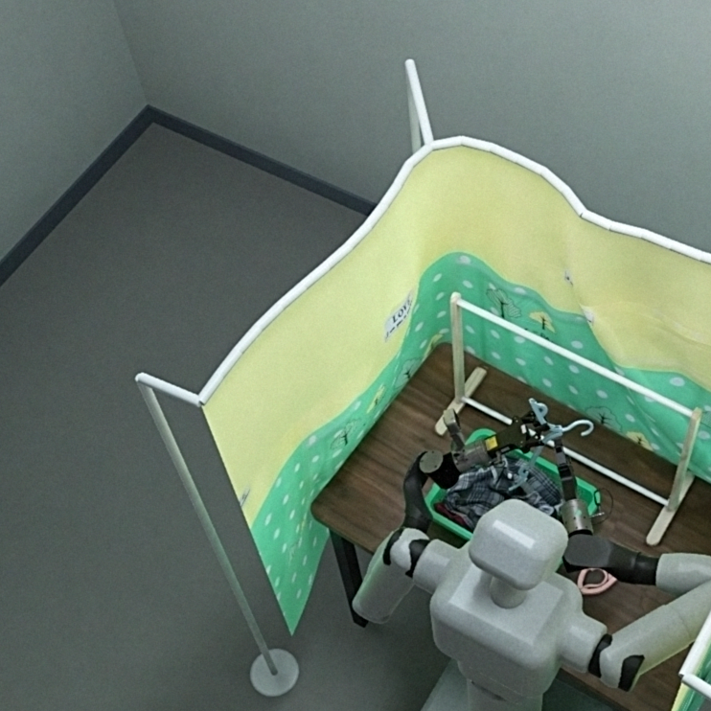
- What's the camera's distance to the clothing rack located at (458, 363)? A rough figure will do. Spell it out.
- three hundred five centimetres
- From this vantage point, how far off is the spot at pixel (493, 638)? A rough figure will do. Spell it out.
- two hundred thirty-three centimetres
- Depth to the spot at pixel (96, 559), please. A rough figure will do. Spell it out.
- three hundred ninety-one centimetres
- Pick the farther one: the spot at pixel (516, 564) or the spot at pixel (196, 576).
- the spot at pixel (196, 576)
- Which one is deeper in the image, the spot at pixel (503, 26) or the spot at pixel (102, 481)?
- the spot at pixel (102, 481)
